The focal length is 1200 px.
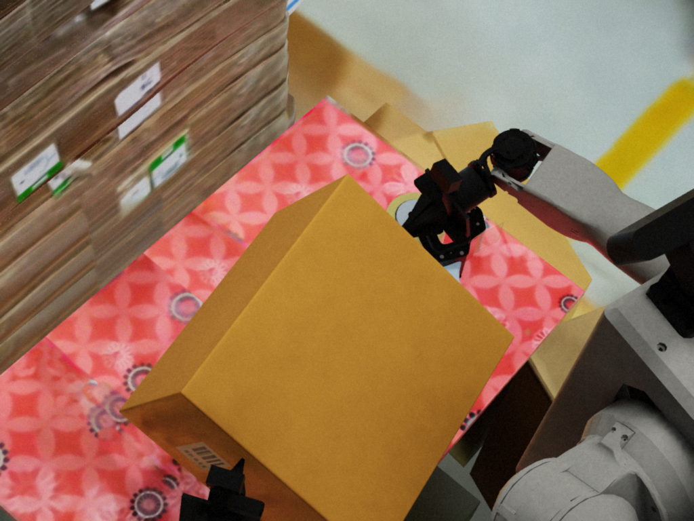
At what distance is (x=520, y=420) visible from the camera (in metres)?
2.335

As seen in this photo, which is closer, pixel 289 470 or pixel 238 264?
pixel 289 470

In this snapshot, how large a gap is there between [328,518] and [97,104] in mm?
727

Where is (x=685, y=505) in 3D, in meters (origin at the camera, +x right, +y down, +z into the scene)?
(0.317, 0.229, 1.123)

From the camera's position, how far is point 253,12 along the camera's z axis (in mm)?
2054

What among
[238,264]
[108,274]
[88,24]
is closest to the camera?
[88,24]

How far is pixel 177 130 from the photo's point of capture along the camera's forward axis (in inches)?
84.02

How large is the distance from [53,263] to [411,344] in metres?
0.691

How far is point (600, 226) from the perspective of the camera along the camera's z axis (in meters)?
1.740

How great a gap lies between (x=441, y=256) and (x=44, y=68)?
28.38 inches

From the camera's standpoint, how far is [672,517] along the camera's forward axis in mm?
1129

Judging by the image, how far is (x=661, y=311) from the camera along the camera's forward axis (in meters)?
1.149

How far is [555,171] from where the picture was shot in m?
1.761

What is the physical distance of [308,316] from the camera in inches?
64.27

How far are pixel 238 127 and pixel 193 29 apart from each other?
1.264 ft

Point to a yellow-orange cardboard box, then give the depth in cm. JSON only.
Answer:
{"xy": [371, 412], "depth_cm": 165.0}

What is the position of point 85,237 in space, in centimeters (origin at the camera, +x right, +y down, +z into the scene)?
(-45.3, -4.0, 207.7)

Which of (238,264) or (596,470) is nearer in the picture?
(596,470)
